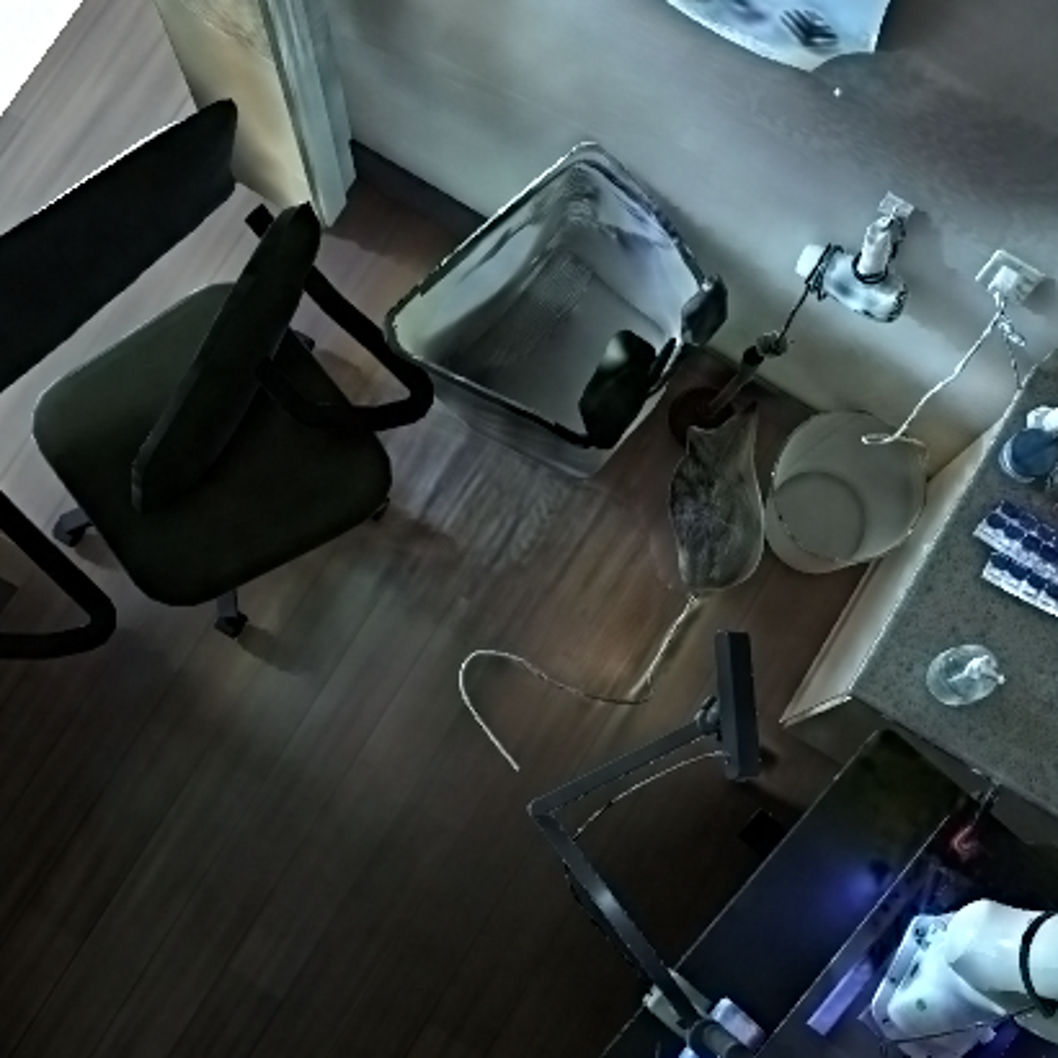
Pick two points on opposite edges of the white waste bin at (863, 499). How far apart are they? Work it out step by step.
True span ≈ 29.3 cm
Edge pixels: (845, 407), (845, 567)
Span in pixels = 567 − 407 = 160 px
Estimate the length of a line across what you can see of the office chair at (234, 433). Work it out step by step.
True span ≈ 57.1 cm
Edge pixels: (105, 545), (368, 319)
Span in pixels = √((368 − 105)² + (545 − 319)²) = 347 px
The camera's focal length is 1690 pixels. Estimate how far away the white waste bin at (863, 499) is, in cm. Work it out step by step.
Depth = focal length × true span ÷ span in pixels = 1690 × 29.3 ÷ 160 = 309.5 cm
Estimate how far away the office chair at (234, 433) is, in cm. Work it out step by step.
Depth = focal length × true span ÷ span in pixels = 1690 × 57.1 ÷ 347 = 278.1 cm
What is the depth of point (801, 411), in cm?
320.6
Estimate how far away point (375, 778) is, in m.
3.231
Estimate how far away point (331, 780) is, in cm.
322.7
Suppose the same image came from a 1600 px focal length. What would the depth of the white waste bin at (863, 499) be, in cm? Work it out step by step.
Depth = focal length × true span ÷ span in pixels = 1600 × 29.3 ÷ 160 = 293.0 cm
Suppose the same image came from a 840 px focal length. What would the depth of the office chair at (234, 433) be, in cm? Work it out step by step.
Depth = focal length × true span ÷ span in pixels = 840 × 57.1 ÷ 347 = 138.2 cm
